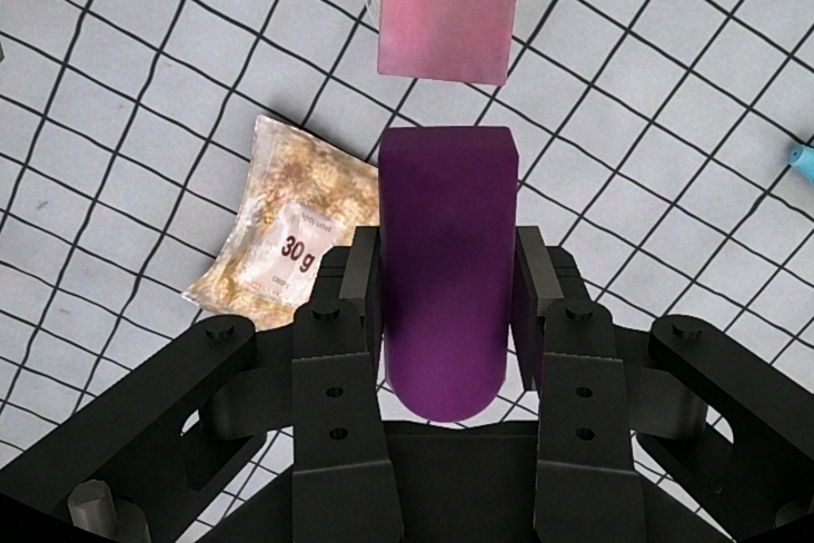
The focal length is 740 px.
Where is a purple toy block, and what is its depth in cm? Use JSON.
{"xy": [426, 233], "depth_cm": 14.7}
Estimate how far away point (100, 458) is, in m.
0.101
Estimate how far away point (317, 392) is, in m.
0.106
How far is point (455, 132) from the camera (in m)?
0.171
